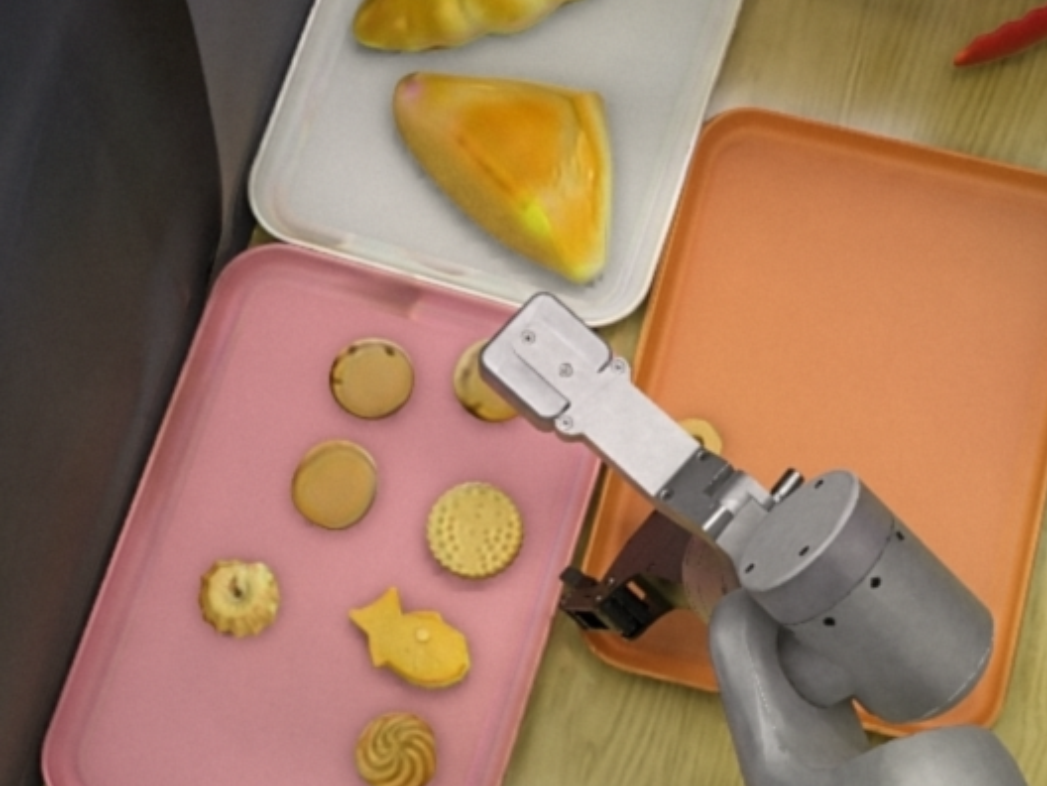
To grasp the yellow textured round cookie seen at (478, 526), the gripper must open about 4.8 cm.
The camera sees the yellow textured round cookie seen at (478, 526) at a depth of 111.0 cm.
